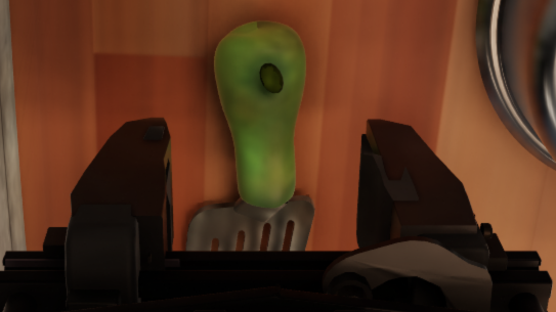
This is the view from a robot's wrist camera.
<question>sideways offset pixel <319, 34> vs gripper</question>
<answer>Close to 1.4cm right.</answer>
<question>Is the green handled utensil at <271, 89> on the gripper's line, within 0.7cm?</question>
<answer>No.</answer>
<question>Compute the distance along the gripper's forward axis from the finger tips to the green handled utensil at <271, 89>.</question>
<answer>About 0.9cm, forward only.</answer>
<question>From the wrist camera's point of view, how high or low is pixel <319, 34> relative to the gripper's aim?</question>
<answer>Just 2.2cm up.</answer>
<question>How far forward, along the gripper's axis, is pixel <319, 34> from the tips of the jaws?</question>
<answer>Something like 3.4cm.</answer>
